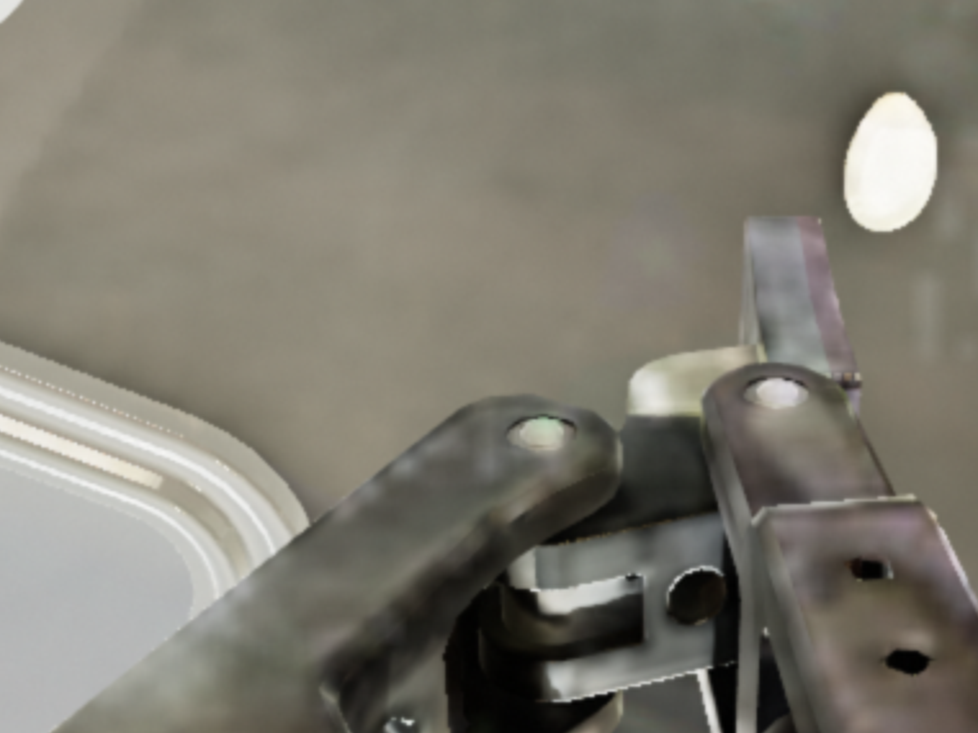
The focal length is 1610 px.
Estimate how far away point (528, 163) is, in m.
0.212
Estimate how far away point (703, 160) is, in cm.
21.2
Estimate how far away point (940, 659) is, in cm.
8.9
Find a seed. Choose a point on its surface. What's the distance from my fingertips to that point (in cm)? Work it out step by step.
Where the fingertips would meet: at (914, 307), depth ≈ 17.0 cm
Seed: at (891, 140), depth ≈ 20.7 cm
Forward = object depth − fingertip depth = 20.7 − 17.0 = 3.7 cm
Right of the fingertips ≈ 0.3 cm
Down from the fingertips ≈ -2.5 cm
Distance = √(forward² + right² + down²) = √(3.7² + 0.3² + (-2.5)²) = 4.5 cm
